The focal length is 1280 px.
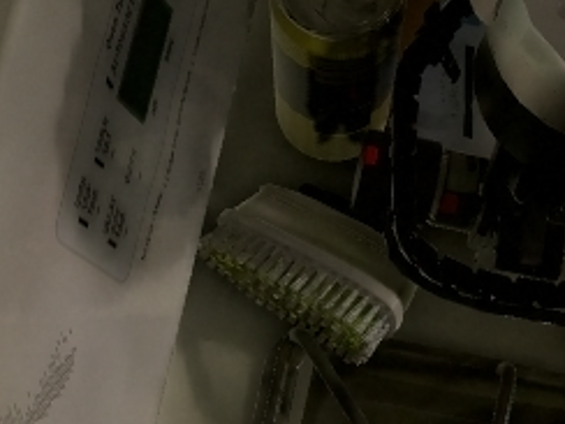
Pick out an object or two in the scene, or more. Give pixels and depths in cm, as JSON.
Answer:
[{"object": "yellow drink can", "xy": [336, 10], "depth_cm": 51.9}, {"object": "scrub brush", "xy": [281, 228], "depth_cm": 61.5}]

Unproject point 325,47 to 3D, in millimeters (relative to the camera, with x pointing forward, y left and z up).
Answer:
(520, -18, 66)

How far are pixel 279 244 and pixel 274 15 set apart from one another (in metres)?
0.123

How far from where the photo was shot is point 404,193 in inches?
19.33

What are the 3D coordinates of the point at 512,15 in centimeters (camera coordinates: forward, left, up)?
(40.2, -7.3, 6.2)

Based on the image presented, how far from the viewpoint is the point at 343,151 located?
2.072ft

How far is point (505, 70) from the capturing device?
424 mm

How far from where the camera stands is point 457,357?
0.614 metres

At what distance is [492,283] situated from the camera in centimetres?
46.1

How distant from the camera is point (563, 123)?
41.9cm

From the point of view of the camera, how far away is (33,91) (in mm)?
385

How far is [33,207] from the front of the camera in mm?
390
